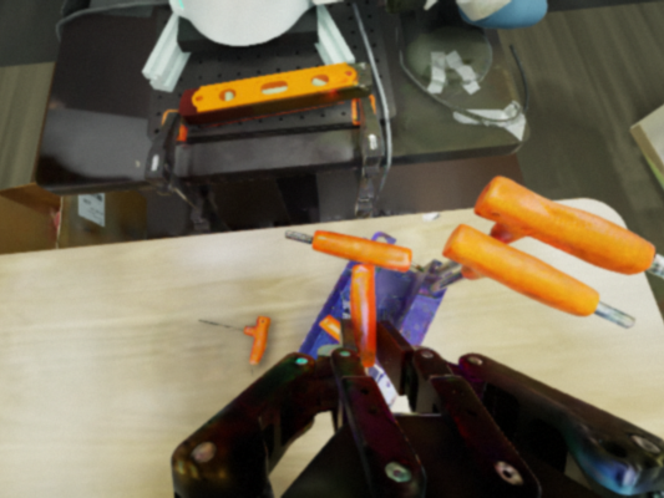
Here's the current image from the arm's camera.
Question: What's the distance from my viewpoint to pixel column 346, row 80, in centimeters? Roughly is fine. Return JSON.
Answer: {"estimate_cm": 33}

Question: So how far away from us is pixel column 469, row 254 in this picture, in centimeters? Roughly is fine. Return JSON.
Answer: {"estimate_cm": 19}

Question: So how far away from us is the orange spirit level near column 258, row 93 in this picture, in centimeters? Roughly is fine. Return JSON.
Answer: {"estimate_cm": 33}

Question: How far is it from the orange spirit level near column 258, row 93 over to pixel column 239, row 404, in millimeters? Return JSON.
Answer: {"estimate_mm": 337}

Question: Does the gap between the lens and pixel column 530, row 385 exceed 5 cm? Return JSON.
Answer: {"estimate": true}

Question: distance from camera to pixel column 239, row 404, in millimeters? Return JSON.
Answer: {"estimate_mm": 89}

